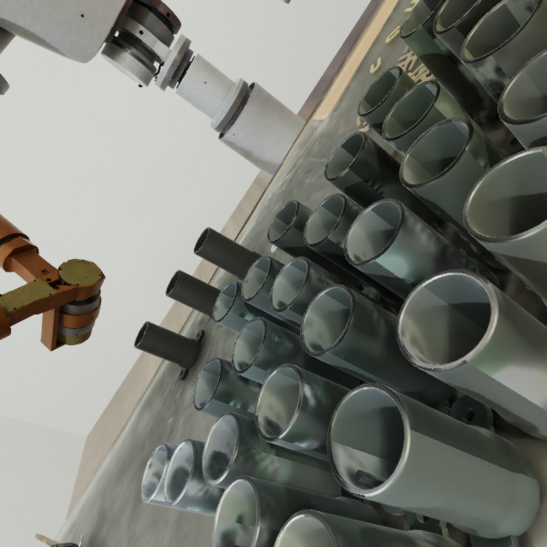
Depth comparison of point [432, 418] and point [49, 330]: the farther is point [49, 330].
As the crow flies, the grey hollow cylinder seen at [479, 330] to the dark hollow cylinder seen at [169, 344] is 23.0 centimeters.
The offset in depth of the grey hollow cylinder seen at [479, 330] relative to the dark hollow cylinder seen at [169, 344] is -18.8 centimeters.
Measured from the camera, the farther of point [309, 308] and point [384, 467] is point [309, 308].
